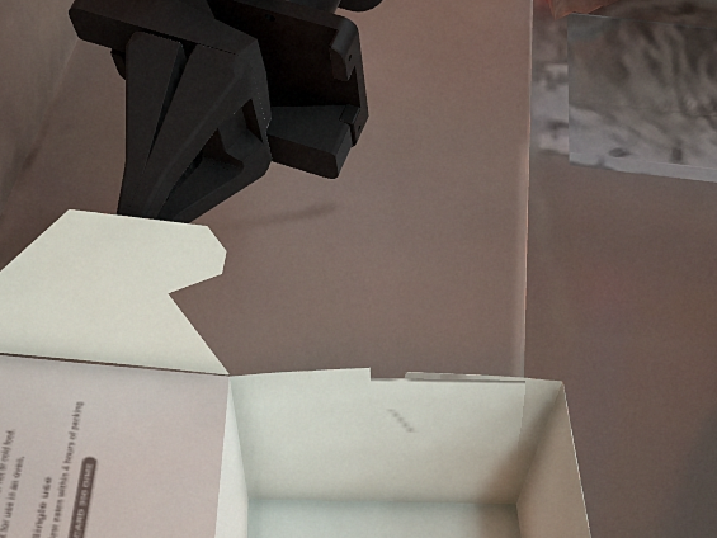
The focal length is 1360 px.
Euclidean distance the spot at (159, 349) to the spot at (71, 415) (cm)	3.9
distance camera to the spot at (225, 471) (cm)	46.1
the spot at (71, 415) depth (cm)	45.6
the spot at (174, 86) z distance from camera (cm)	46.9
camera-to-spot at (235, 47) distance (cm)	46.4
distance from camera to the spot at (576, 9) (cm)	105.1
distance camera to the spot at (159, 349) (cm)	47.5
